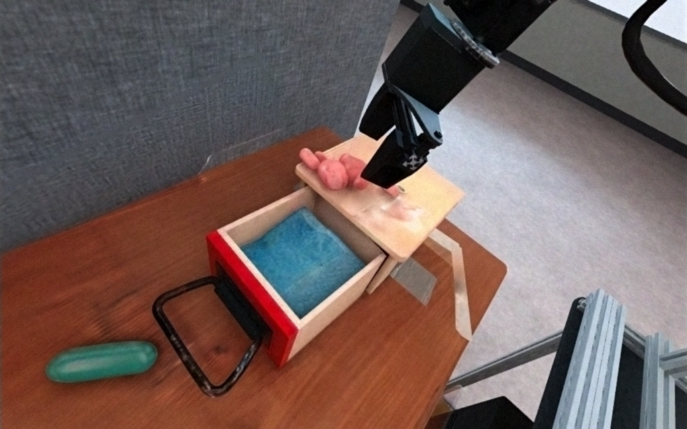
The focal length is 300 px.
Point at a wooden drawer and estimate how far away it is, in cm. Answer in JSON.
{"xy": [241, 275], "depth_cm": 25.1}
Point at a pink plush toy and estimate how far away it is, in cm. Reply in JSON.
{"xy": [348, 170], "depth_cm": 31.5}
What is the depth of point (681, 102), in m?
0.116
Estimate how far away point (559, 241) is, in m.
1.675
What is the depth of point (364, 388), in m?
0.301
